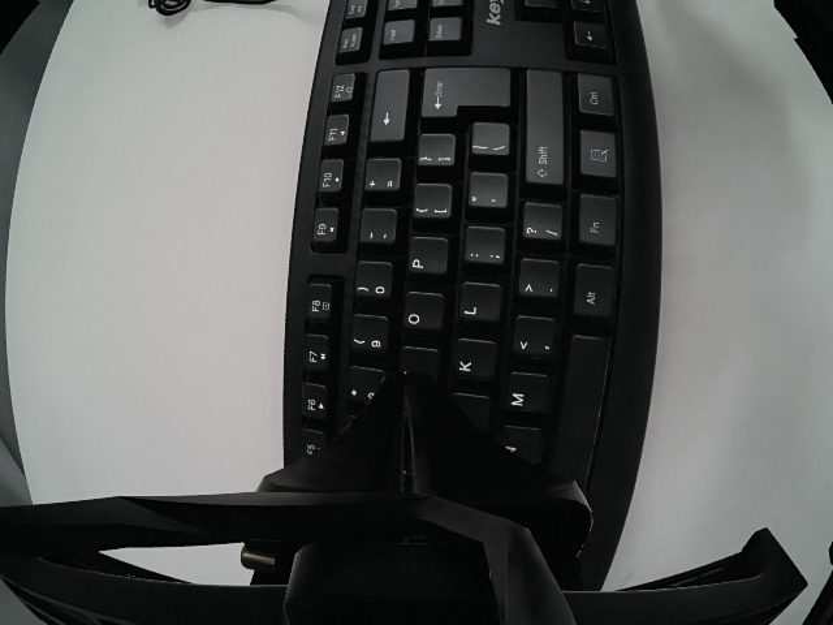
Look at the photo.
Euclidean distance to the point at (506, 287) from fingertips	5.2 cm
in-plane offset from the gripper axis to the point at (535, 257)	4.4 cm right and 4.3 cm up
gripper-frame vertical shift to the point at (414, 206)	5.8 cm up
